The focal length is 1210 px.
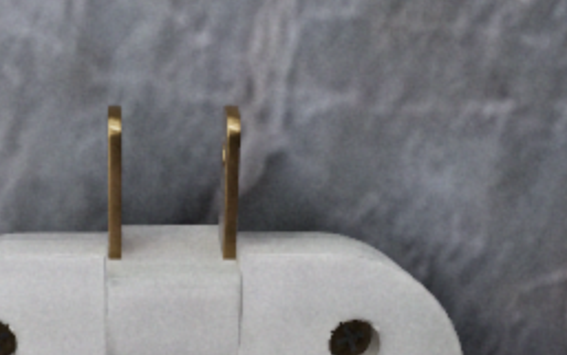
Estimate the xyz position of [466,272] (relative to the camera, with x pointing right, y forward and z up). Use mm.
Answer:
(22, 152, -12)

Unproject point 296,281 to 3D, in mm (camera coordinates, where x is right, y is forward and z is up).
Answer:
(1, 133, -11)

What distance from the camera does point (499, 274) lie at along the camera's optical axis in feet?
0.500

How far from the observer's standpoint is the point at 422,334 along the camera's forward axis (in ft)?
0.443

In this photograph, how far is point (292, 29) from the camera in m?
0.146

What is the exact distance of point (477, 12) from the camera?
148 mm

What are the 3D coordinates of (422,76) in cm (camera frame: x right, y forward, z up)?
(1.6, 14.8, 1.2)

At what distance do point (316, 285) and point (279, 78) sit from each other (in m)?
0.027

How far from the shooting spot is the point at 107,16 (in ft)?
0.468

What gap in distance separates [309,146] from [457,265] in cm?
2.3

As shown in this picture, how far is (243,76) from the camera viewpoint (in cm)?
14.6

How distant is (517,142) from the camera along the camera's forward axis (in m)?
0.151

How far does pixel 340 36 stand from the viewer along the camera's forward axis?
0.146 m

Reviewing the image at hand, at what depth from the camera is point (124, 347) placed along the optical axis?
131 mm
